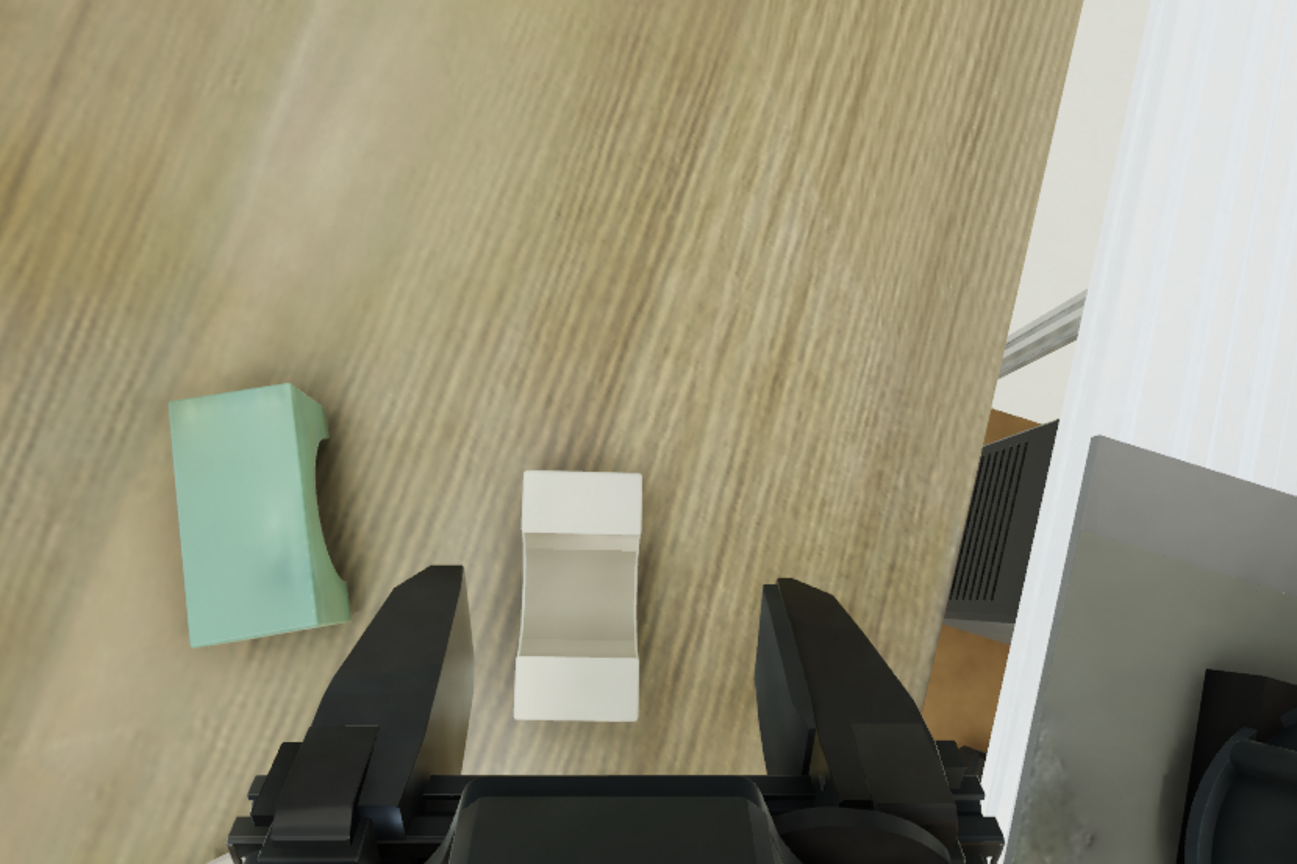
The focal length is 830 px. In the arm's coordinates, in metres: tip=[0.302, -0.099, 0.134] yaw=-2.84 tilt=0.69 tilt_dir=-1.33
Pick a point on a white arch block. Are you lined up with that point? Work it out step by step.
White arch block: pixel (597, 508)
Spot straight below the gripper: (604, 610)
Offset right in the picture ~ -0.002 m
Offset up in the picture ~ 0.026 m
Picture right, in the arm's axes = (cos(yaw), sin(yaw)) = (cos(-2.84), sin(-2.84)) = (-0.955, -0.297)
Picture up, in the arm's axes = (-sin(yaw), cos(yaw)) = (0.297, -0.955)
Move = offset right * picture right + offset up * picture up = -0.002 * (-0.955, -0.297) + 0.026 * (0.297, -0.955) = (0.010, -0.024) m
New position = tip + move = (0.302, -0.099) + (0.010, -0.024) = (0.312, -0.123) m
Length of the move = sqrt(0.010**2 + (-0.024)**2) = 0.026 m
Lined up (within 0.02 m)? 0.026 >= 0.02, so no
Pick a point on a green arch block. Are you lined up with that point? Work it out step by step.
Green arch block: pixel (238, 456)
Spot straight below the gripper: (604, 610)
Offset right in the picture ~ -0.091 m
Offset up in the picture ~ 0.039 m
Picture right, in the arm's axes = (cos(yaw), sin(yaw)) = (cos(-2.84), sin(-2.84)) = (-0.955, -0.297)
Picture up, in the arm's axes = (-sin(yaw), cos(yaw)) = (0.297, -0.955)
Move = offset right * picture right + offset up * picture up = -0.091 * (-0.955, -0.297) + 0.039 * (0.297, -0.955) = (0.098, -0.010) m
New position = tip + move = (0.302, -0.099) + (0.098, -0.010) = (0.400, -0.109) m
Length of the move = sqrt(0.098**2 + (-0.010)**2) = 0.099 m
Lined up (within 0.02 m)? 0.099 >= 0.02, so no
